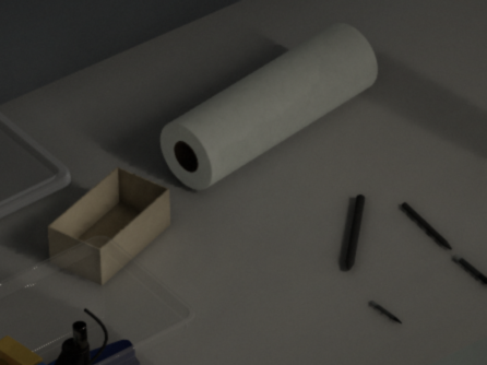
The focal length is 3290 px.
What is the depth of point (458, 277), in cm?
414.9
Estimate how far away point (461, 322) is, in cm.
408.3
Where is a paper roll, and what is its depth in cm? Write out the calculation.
Location: (268, 114)
Edge pixels: (169, 166), (370, 44)
Size in the image = √((370 - 169)² + (166 - 44)²) = 235 px
True size ≈ 32.6 cm
Distance from the camera = focal length · true size / size in the image = 3290 · 32.6 / 235 = 456.4 cm
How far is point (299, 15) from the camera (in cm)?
459.9
